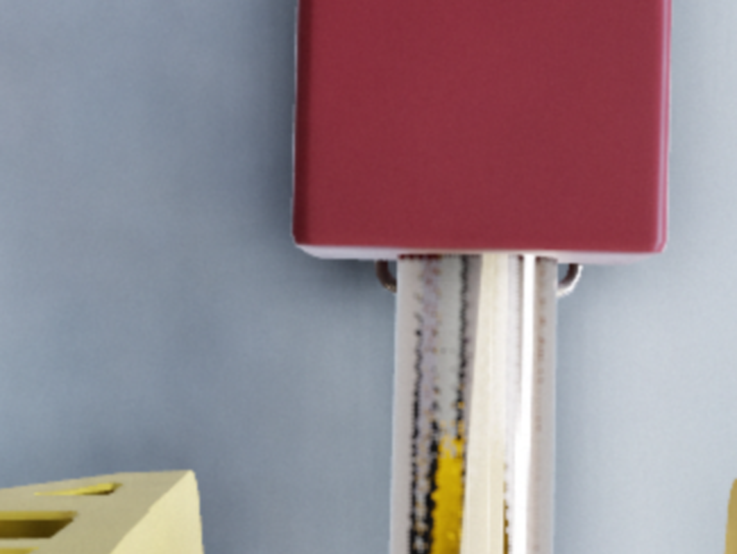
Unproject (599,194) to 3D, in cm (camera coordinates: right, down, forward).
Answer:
(1.9, -0.7, 13.5)

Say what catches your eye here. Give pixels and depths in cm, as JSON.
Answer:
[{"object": "dark red polish bottle", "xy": [484, 10], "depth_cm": 13.5}]

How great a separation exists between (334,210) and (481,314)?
0.59 inches

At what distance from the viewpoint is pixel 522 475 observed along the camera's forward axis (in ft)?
0.455

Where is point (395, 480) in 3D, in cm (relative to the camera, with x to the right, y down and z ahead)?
(0.2, 1.7, 14.3)

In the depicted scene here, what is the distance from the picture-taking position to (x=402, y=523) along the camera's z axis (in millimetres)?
141

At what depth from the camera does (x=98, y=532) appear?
0.093 m

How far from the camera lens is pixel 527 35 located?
0.443ft

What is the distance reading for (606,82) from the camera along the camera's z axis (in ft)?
0.442

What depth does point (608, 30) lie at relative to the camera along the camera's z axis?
0.135 m

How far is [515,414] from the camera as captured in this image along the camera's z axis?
13.9cm

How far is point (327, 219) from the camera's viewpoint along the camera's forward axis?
0.135 metres

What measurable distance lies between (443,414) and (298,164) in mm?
24

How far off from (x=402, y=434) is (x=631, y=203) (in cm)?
2.8
